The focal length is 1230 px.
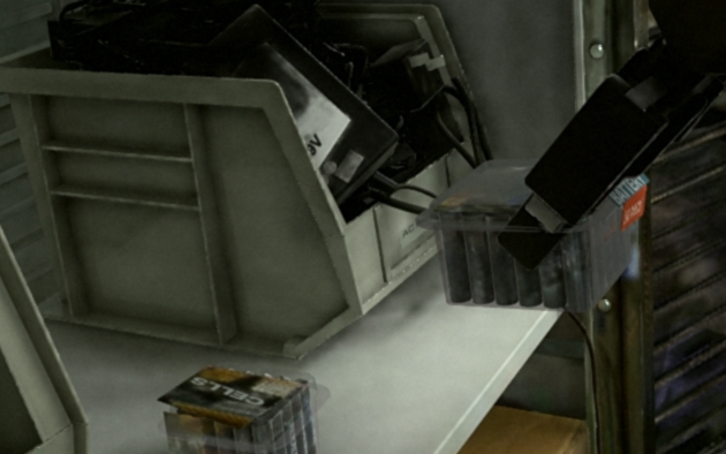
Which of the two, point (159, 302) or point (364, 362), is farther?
point (159, 302)

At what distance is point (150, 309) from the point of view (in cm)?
82.6

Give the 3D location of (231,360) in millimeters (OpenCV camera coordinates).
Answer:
(-83, 83, 769)

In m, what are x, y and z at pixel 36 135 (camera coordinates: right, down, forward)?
(-0.213, -0.060, 0.793)

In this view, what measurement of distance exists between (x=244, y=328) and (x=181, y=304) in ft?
0.163

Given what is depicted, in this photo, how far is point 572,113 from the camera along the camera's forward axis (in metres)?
0.849

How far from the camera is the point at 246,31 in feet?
2.478

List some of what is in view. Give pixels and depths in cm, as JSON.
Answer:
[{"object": "battery pack", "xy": [263, 413], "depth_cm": 60.7}, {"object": "gray storage bin", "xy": [119, 210], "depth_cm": 80.2}]

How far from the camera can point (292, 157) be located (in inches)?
27.42

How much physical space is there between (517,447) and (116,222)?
31.4 cm

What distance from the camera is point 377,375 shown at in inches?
28.88

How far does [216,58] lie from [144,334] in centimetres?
19.5

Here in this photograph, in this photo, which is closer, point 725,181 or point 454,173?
point 454,173

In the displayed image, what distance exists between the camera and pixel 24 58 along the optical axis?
0.819 metres

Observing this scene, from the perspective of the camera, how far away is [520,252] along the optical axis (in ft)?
1.732

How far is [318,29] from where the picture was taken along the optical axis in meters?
0.886

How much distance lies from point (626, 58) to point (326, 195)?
0.218 meters

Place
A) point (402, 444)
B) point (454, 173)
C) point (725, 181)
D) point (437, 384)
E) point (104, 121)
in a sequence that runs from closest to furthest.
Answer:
point (402, 444) < point (437, 384) < point (104, 121) < point (454, 173) < point (725, 181)
